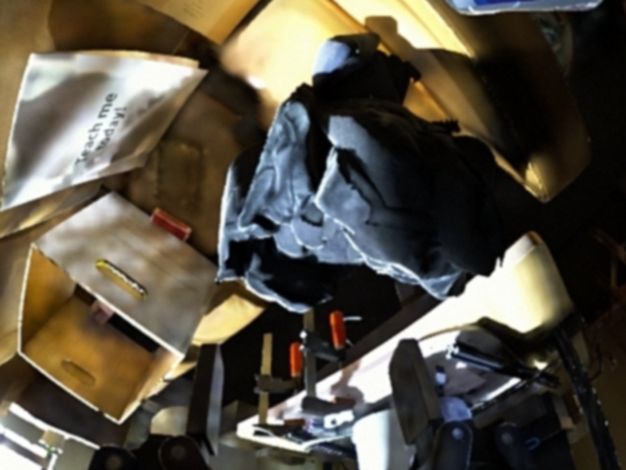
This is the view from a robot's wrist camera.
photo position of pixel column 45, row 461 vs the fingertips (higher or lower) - lower
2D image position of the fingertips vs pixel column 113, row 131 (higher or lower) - lower
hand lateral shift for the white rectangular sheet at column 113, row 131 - 24.3 cm left
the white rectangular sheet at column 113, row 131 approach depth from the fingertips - 34.3 cm
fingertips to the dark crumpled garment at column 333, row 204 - 13.0 cm
